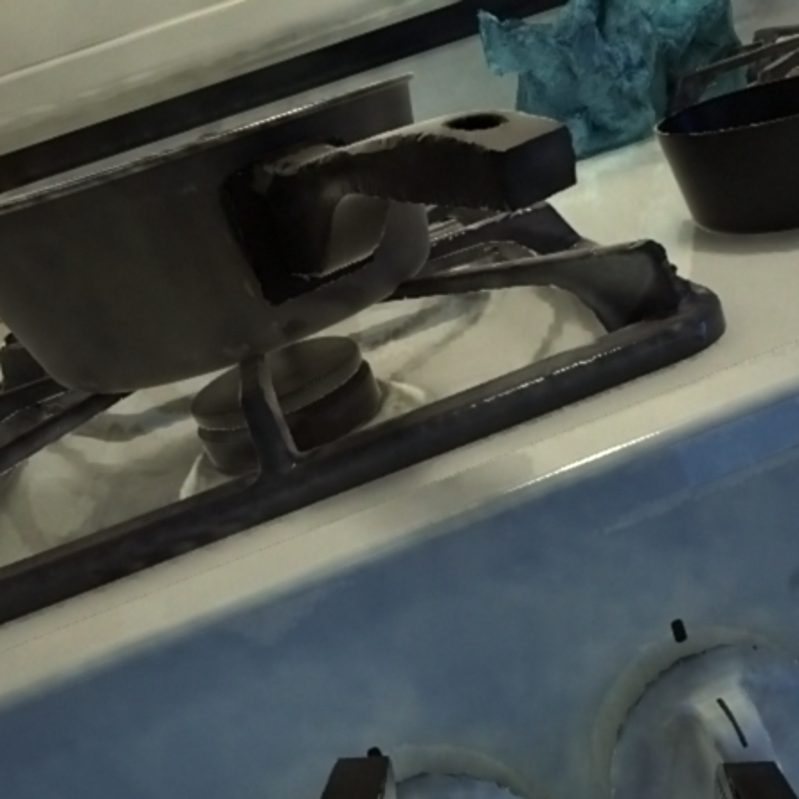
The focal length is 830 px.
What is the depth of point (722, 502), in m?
0.186
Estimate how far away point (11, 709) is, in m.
0.165
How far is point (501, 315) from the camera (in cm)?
38.3
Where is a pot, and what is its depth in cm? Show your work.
Location: (180, 267)
Edges: (225, 130), (291, 343)
Span in pixels = √((291 − 225)² + (343 − 130)²) = 223 px
Physical span ≈ 5.9 cm
Depth = focal length × physical span / span in pixels = 830 × 5.9 / 223 = 22.0 cm
